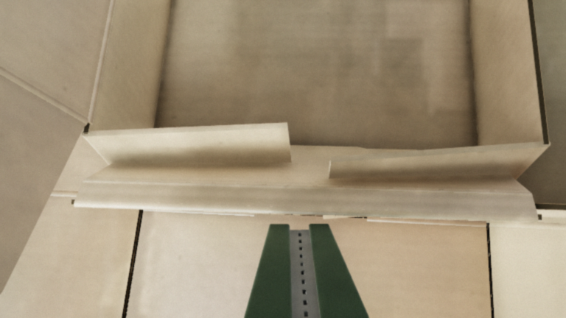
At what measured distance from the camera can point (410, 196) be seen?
0.467 feet

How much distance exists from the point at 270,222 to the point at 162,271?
3.8cm

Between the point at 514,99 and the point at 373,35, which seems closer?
the point at 514,99

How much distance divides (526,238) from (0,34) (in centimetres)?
15.9

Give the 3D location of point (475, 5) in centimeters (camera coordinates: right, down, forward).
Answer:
(6.7, -5.3, 20.8)

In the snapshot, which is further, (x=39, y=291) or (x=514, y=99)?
(x=39, y=291)

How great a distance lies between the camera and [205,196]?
0.145 meters

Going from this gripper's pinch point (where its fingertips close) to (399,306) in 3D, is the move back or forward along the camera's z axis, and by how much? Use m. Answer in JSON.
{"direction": "forward", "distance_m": 0.041}

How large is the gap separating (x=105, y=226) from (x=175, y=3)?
8.8cm

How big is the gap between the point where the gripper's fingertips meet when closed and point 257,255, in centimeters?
5.1

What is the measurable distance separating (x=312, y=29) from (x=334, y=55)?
0.014 metres

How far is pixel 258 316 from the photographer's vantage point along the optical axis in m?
0.097

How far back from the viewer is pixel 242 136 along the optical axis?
155 millimetres

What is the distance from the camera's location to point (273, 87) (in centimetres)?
21.1

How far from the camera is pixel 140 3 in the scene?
0.624 feet

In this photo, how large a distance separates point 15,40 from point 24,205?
37 millimetres

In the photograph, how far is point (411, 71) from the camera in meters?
0.209

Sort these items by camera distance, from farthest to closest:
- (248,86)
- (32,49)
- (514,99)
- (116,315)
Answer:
1. (248,86)
2. (116,315)
3. (514,99)
4. (32,49)

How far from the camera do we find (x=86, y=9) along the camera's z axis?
0.156 meters

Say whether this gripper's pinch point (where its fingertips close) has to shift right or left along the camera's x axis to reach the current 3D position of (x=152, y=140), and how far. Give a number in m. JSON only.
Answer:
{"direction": "left", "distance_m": 0.038}

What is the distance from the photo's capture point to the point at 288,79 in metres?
0.211

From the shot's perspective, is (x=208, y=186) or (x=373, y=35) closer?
(x=208, y=186)

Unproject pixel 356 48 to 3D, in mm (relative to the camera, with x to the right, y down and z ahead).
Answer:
(26, -39, 214)

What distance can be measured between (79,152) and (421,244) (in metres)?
0.120

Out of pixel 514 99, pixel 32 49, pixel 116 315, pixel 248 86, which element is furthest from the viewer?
pixel 248 86

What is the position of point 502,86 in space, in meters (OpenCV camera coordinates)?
(0.064, -0.021, 0.174)

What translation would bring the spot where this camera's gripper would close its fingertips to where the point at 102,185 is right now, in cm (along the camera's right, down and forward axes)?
(-4.9, -2.1, 0.8)
